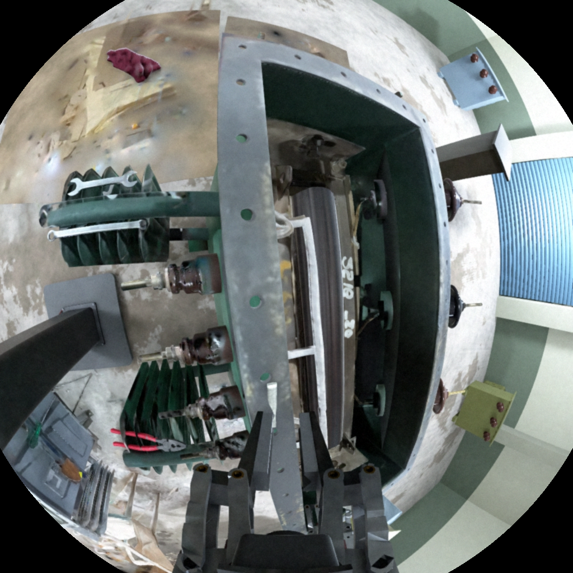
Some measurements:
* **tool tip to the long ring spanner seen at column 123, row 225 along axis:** 0.168 m.
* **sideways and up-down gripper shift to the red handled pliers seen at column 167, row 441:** Left: 0.261 m, down: 0.245 m.
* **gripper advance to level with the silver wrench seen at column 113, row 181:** 0.151 m.
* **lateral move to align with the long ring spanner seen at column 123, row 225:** Left: 0.280 m.
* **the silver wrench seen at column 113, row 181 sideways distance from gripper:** Left: 0.308 m.
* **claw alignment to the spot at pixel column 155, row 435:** Left: 0.297 m, down: 0.243 m.
